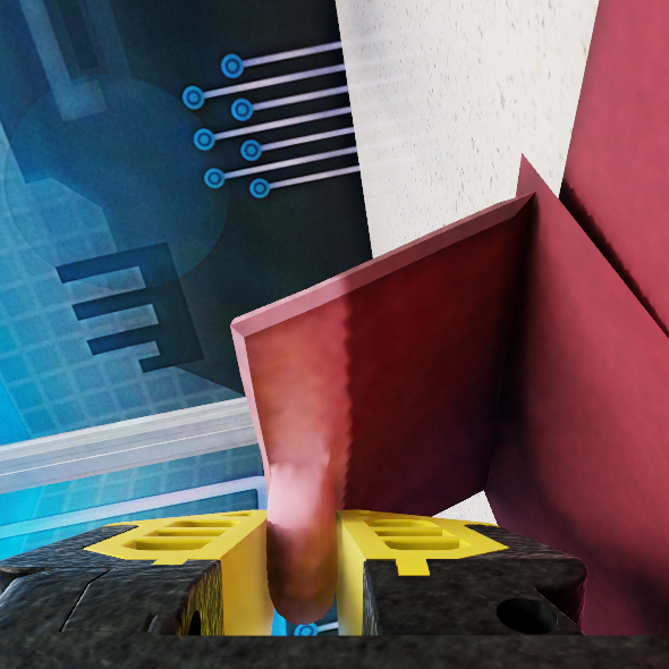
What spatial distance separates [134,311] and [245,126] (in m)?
0.223

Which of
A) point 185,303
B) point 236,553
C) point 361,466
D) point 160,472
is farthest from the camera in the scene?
point 160,472

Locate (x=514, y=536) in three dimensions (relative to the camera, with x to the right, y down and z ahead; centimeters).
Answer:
(2.6, 2.9, 9.7)

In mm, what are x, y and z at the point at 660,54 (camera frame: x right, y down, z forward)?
(39, -34, 83)

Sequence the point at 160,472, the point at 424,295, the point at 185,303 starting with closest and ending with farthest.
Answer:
the point at 424,295 < the point at 185,303 < the point at 160,472

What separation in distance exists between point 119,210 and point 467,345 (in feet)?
1.878

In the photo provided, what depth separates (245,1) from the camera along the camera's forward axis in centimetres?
56.7

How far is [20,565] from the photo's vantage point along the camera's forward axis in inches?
2.91

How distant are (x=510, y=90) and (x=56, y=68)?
20.70 inches

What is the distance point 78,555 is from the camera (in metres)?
0.081

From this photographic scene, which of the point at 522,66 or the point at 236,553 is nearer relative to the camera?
the point at 236,553

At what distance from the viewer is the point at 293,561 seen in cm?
11.6

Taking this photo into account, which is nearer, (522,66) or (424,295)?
(424,295)

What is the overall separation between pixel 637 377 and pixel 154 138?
0.585m

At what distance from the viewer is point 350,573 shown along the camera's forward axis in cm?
9.9

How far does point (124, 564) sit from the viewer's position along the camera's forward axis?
0.246 feet

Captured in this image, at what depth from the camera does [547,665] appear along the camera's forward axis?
0.178 feet

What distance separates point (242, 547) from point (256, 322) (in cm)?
3.2

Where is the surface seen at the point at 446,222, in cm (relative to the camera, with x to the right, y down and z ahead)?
(4.4, -4.4, 26.7)

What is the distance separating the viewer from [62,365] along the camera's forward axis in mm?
724

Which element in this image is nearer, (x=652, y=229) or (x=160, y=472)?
(x=652, y=229)

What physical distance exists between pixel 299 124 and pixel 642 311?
56.4 cm

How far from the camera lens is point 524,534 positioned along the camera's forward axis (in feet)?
0.614
